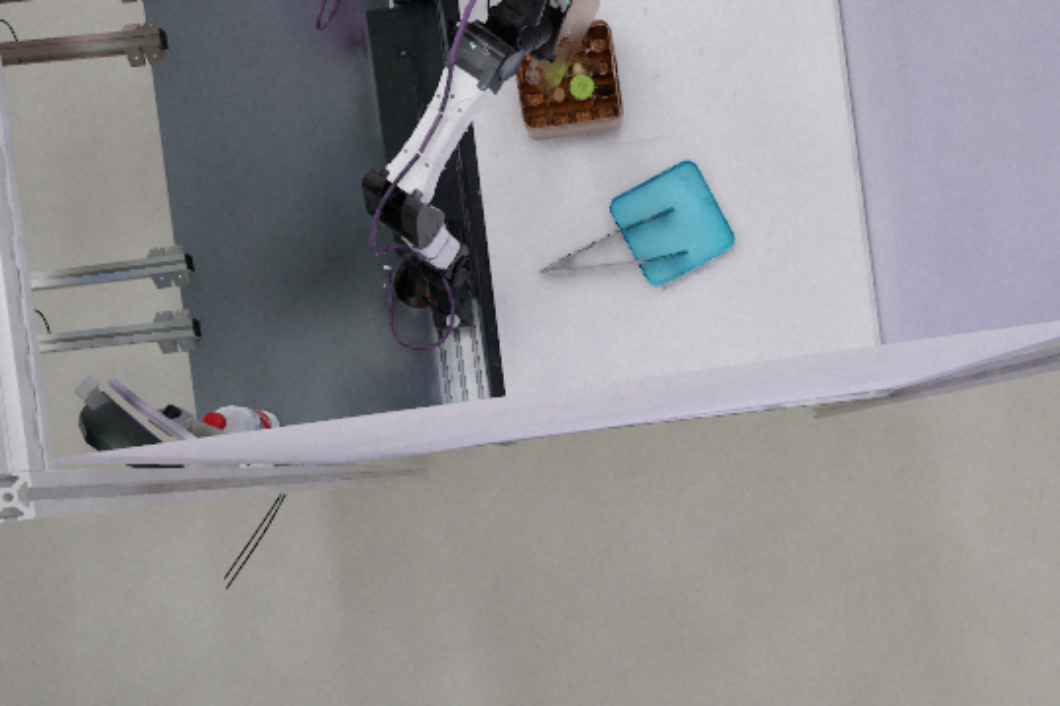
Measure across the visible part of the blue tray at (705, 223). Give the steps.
Physical span ≈ 18.8 cm
Edges: (648, 178), (695, 267)
Span in the image = √((695 - 648)² + (267 - 178)²) = 101 px
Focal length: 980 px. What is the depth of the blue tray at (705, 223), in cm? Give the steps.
Depth = focal length · physical span / span in the image = 980 · 18.8 / 101 = 182.4 cm
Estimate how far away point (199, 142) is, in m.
1.798
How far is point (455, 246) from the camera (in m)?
1.629
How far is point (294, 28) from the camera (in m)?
1.807
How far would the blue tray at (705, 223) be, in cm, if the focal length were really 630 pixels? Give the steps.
Depth = focal length · physical span / span in the image = 630 · 18.8 / 101 = 117.3 cm
